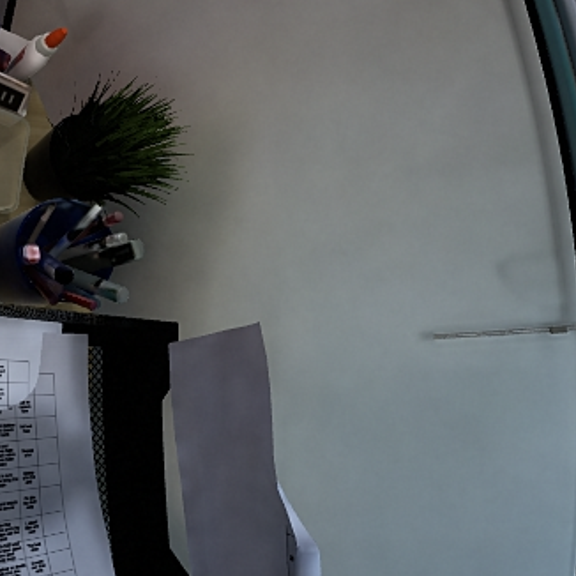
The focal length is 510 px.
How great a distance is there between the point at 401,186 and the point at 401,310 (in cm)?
10.3

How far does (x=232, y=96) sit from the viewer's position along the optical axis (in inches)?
20.25

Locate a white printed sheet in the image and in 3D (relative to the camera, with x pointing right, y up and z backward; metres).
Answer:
(225, 387), at (-0.025, -0.039, -0.197)

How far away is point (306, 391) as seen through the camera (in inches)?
17.76

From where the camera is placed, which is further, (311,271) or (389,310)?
(311,271)

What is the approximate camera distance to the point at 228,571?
0.20m

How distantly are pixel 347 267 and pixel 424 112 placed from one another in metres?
0.15

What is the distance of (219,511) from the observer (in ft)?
0.69

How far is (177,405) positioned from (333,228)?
8.98 inches

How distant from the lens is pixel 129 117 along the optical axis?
1.388 feet

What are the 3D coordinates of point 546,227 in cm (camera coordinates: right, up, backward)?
(19.4, 4.6, -34.7)

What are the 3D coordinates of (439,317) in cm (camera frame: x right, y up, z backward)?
(11.9, -2.3, -39.0)

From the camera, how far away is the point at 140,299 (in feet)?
1.88

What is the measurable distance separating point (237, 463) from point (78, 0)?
82.8 centimetres

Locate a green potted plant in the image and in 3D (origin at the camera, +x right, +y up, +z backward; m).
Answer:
(117, 165), at (-0.145, 0.104, -0.408)

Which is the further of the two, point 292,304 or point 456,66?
point 292,304

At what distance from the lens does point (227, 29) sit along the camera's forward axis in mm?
526

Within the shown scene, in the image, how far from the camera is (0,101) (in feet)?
1.36
